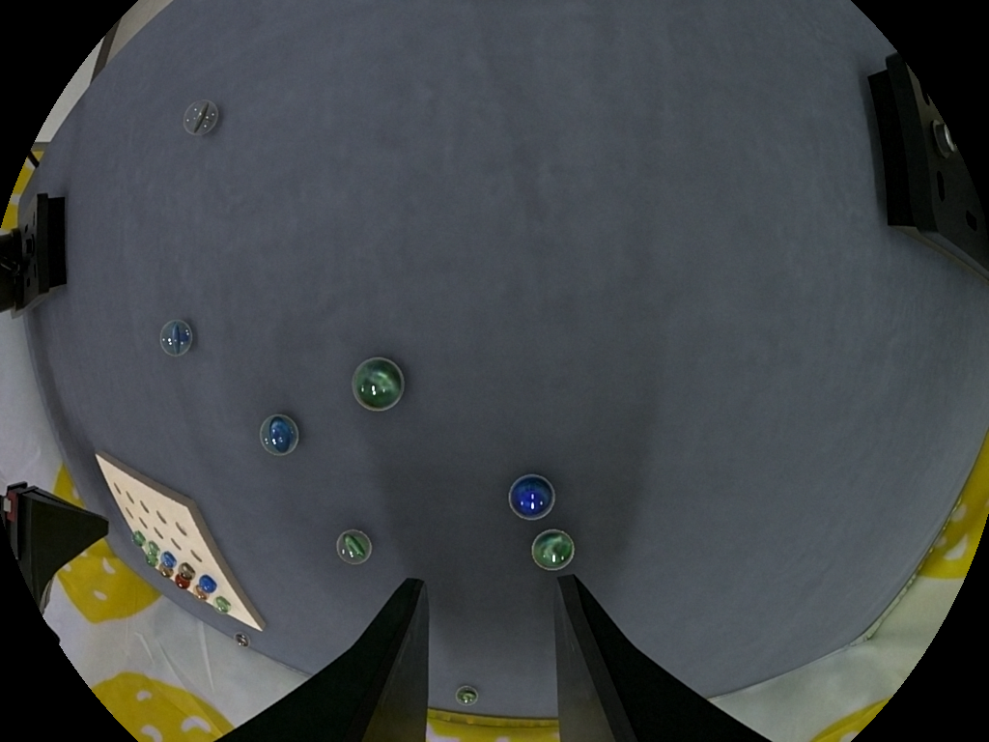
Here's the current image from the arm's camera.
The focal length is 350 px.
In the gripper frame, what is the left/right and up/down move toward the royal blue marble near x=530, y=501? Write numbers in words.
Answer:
right by ten millimetres, up by twenty-five millimetres
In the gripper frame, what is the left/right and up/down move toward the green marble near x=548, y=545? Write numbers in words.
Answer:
right by seventeen millimetres, up by six millimetres
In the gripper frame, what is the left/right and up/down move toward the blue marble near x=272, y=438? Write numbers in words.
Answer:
left by seventy-one millimetres, up by thirty-nine millimetres
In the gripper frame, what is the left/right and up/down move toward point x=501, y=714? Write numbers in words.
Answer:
right by six millimetres, down by two hundred fifteen millimetres
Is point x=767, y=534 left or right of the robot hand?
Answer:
right
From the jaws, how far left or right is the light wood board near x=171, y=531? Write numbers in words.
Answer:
left by two hundred eleven millimetres
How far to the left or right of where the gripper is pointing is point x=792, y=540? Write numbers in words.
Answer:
right by one hundred thirty-seven millimetres
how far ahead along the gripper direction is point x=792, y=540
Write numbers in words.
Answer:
thirty-five millimetres
